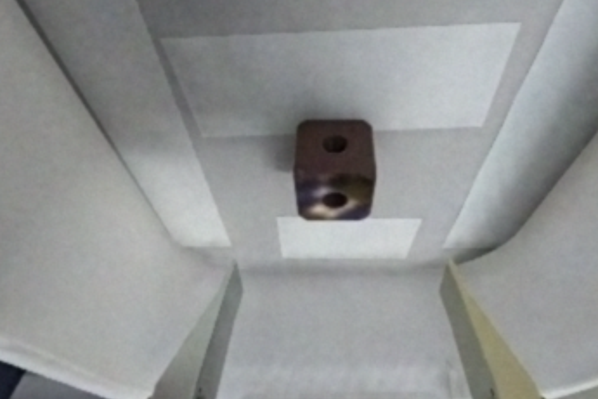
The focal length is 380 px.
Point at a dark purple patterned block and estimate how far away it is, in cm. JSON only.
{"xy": [337, 163], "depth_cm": 15.7}
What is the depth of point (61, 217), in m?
0.16
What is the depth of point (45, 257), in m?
0.15
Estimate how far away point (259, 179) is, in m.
0.21
